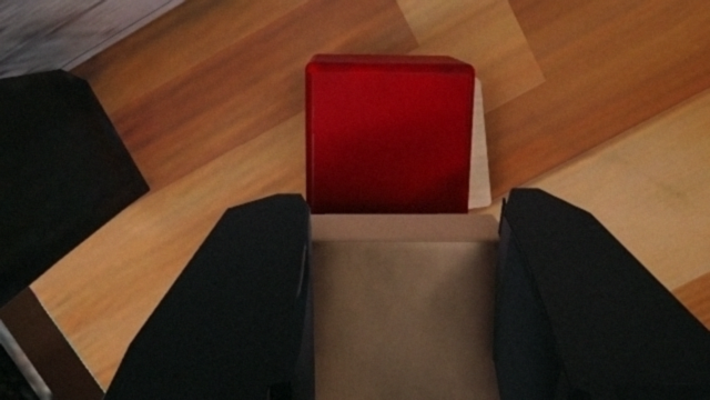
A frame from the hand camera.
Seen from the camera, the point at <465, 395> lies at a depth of 10cm.
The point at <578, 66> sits 23cm from the camera.
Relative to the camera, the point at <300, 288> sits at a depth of 8cm.
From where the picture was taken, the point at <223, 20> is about 23cm away.
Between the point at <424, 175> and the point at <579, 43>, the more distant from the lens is the point at <579, 43>.
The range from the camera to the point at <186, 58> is 23cm.
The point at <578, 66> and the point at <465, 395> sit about 16cm from each other.
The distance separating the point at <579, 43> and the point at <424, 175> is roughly 13cm.
